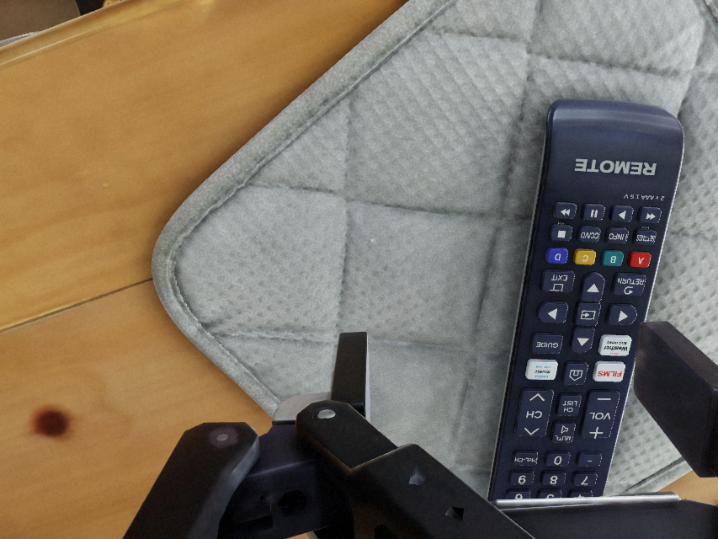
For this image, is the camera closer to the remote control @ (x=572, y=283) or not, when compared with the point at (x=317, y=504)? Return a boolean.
false

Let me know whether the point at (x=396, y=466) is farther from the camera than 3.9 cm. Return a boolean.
true

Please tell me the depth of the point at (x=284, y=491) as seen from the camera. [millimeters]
It's about 114 mm away.

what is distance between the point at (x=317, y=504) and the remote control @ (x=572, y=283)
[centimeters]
Roughly 11.8 cm in a straight line.

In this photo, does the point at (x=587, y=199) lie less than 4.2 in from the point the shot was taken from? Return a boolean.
false

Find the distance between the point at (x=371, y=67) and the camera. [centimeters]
Looks like 19.5 cm.

